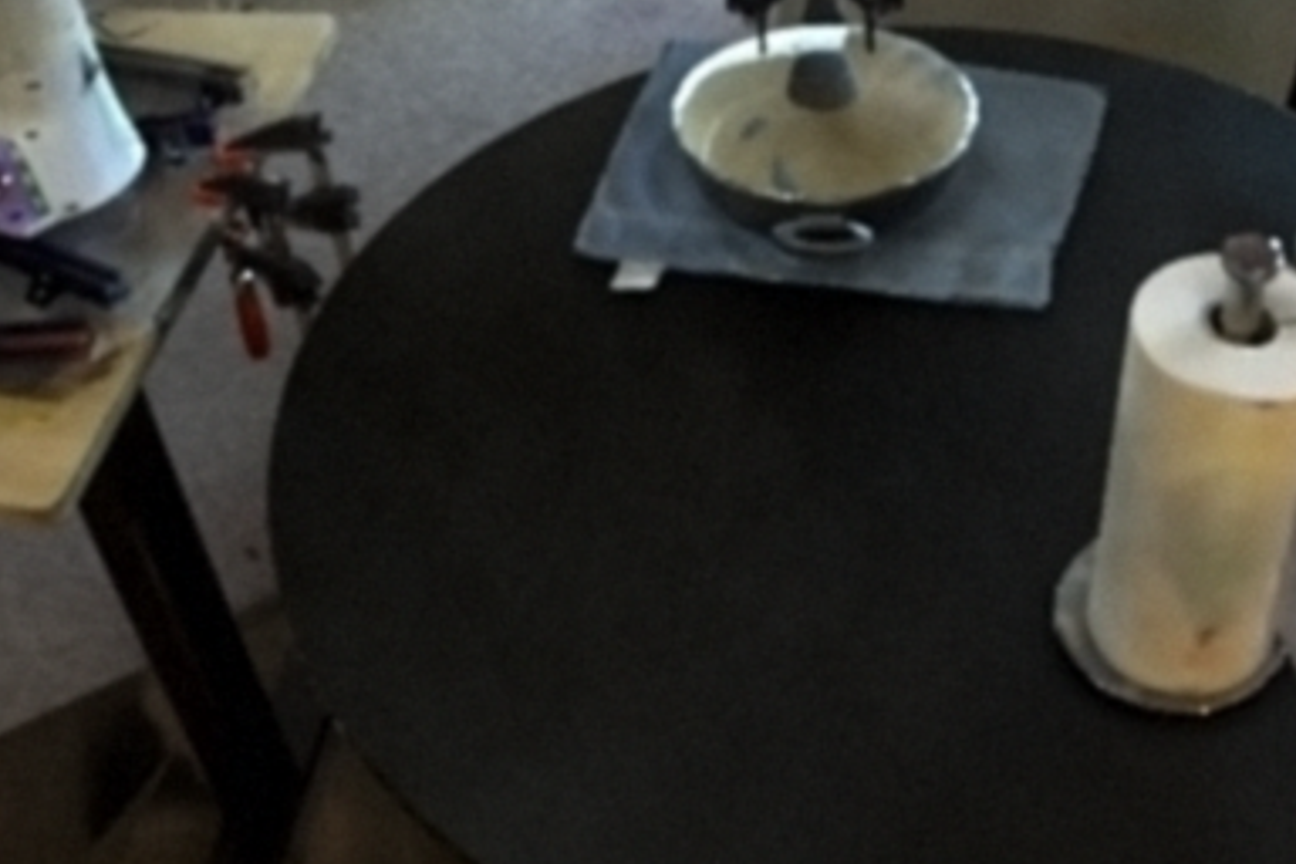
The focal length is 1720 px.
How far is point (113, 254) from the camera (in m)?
1.457
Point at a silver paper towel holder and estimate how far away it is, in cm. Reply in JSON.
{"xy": [1078, 575], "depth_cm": 114.7}
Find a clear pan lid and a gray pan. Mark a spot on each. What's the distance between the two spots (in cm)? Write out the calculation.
Clear pan lid: pixel (734, 113), depth ≈ 148.1 cm
Gray pan: pixel (808, 227), depth ≈ 136.9 cm
Gap in the image plane ≈ 11.2 cm
Depth gap = 148.1 - 136.9 = 11.2 cm
Total distance = sqrt(gap in the image plane^2 + depth gap^2) = sqrt(11.2^2 + 11.2^2) = 15.8 cm
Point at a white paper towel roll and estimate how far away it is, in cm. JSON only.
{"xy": [1250, 430], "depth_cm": 89.0}
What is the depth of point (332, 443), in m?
1.353
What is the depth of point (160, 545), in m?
1.548
